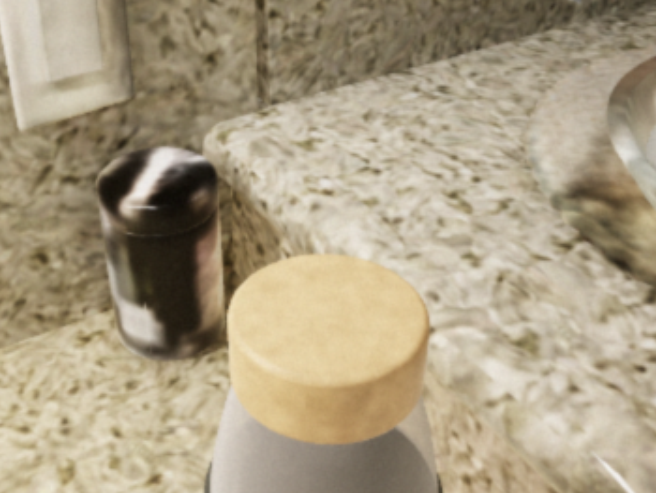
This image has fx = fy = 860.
Query: Ranking the spot at pixel (568, 415) and the black tin at pixel (147, 188) by distance from the camera, which comes out farther?
A. the black tin at pixel (147, 188) B. the spot at pixel (568, 415)
Result: A
Query: Please report the distance between the lens and the spot at pixel (478, 77).
A. 579 cm B. 272 cm C. 128 cm D. 60 cm
Result: D
Query: Distance of the spot at pixel (520, 327) from the lens?
A. 39 cm B. 106 cm C. 64 cm
Result: A
Query: Order the spot at pixel (463, 64) and the spot at pixel (23, 462) by distance to the camera: which is closest?
A. the spot at pixel (23, 462) B. the spot at pixel (463, 64)
Result: A
Query: From the camera, how far is the spot at pixel (340, 119)?
A. 80 cm B. 55 cm
Result: B
Query: how far away is the spot at pixel (25, 25) from the camera in this shot
A. 43 cm B. 22 cm
Result: A
